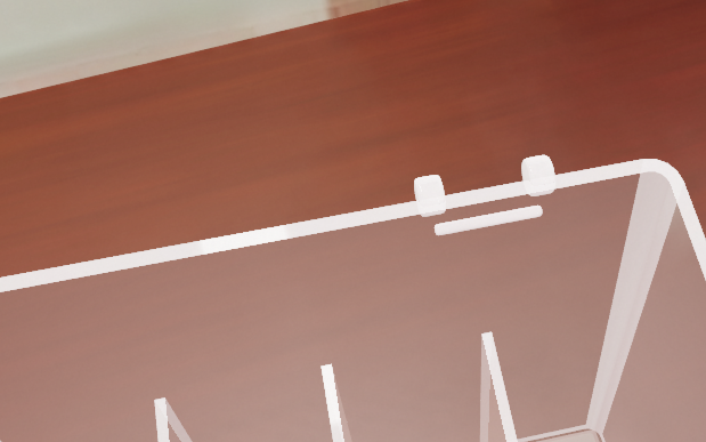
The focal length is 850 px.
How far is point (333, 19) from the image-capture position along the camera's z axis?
0.300m

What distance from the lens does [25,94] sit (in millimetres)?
292

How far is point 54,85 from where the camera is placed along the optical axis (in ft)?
0.965

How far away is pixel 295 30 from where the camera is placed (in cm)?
29.9

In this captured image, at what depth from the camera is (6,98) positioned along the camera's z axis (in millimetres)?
292

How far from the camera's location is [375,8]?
0.302 m

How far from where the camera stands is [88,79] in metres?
0.294
